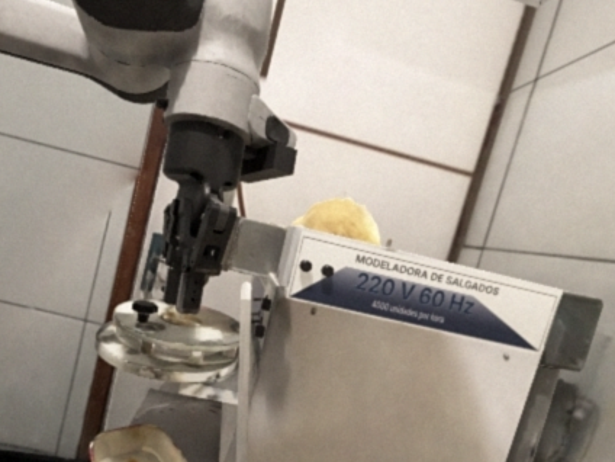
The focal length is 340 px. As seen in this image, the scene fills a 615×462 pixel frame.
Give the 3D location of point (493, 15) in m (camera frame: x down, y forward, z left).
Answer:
(-0.610, 1.152, -0.515)

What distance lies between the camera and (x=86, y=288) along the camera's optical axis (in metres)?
0.907

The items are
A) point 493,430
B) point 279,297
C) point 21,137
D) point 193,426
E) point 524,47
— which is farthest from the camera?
point 524,47

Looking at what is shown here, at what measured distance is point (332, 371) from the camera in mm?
471

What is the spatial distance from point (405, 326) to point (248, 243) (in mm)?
264

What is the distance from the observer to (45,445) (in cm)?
88.0

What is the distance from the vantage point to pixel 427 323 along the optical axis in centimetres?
49.9

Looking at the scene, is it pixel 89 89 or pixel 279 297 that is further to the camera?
pixel 89 89

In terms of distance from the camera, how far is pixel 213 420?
0.868 meters

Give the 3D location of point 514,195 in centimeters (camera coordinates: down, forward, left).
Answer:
(-8.4, 102.4, -53.1)

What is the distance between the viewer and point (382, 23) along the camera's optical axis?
1.084 m

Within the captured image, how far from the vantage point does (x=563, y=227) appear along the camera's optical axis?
0.856 meters

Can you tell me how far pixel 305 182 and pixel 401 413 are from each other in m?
0.699

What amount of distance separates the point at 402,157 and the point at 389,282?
2.312ft

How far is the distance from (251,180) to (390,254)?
215 mm

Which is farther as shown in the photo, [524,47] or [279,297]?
[524,47]

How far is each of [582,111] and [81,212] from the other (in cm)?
127.6

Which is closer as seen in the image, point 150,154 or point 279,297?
point 279,297

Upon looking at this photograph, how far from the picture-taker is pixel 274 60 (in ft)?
3.351

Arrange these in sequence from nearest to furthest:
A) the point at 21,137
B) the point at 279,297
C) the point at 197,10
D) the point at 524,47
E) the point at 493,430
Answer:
1. the point at 197,10
2. the point at 279,297
3. the point at 493,430
4. the point at 21,137
5. the point at 524,47

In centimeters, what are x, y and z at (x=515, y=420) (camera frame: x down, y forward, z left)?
(28.4, 53.8, -29.9)

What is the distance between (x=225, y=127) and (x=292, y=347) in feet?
0.977

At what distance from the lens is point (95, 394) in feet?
2.980
